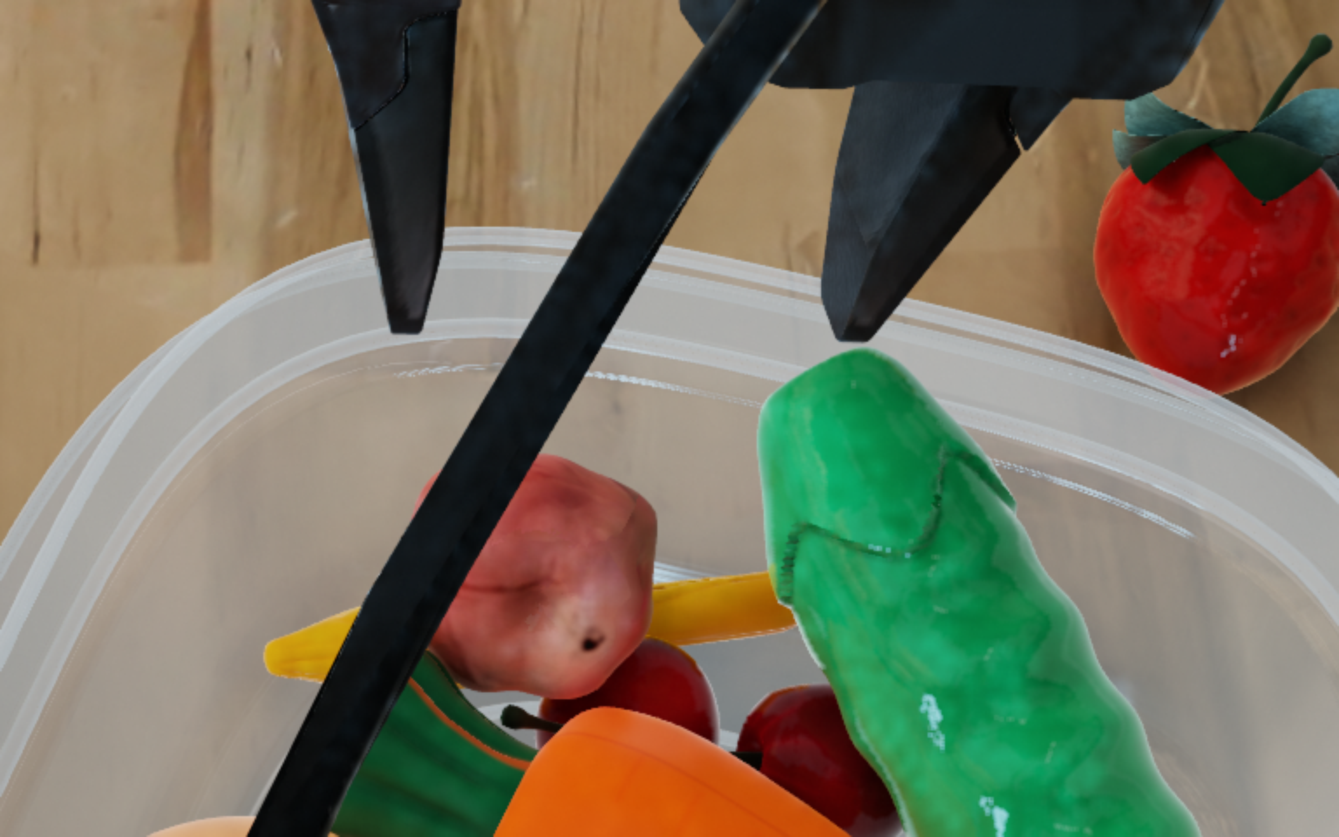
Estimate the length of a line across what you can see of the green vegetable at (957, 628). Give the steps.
Physical size ≈ 2.9 cm
Edges: (835, 697), (1049, 577)
Size in pixels = √((1049 − 835)² + (697 − 577)²) = 245 px
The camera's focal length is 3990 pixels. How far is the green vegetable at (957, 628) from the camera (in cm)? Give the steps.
Distance from the camera = focal length × physical size ÷ size in pixels = 3990 × 2.9 ÷ 245 = 47.2 cm
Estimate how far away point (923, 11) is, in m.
0.33
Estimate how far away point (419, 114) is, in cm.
41.2
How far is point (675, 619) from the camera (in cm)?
49.9
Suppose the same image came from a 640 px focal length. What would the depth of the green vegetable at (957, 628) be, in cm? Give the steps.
Distance from the camera = focal length × physical size ÷ size in pixels = 640 × 2.9 ÷ 245 = 7.6 cm
